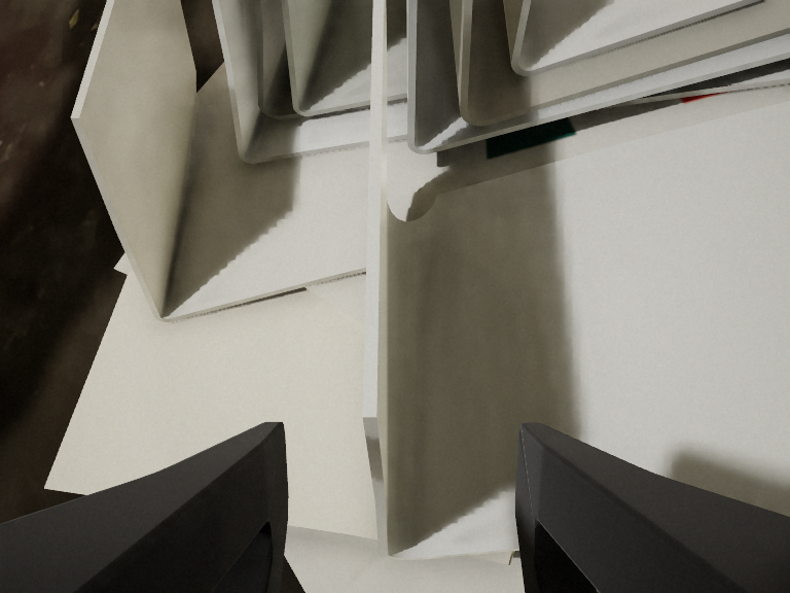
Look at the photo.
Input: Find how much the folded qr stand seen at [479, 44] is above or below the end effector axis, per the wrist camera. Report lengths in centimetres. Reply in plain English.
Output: Target offset 4 centimeters up.
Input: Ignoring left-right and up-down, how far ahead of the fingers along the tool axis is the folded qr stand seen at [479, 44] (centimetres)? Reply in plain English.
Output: 15 centimeters or so.
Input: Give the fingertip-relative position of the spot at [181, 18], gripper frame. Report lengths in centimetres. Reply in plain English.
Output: 7 centimeters to the left, 5 centimeters up and 20 centimeters forward to get there.
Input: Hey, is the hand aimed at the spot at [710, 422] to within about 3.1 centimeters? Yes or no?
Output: no
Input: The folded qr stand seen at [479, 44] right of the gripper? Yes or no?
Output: yes
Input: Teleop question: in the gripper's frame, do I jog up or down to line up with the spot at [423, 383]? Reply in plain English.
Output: To aim directly at the spot at [423, 383], the end effector must shift, in its own frame, down.
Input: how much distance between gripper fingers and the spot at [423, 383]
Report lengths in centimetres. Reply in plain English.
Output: 10 centimeters.
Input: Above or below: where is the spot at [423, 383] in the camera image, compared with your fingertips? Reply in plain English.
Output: The spot at [423, 383] appears above the fingertips in the camera image.
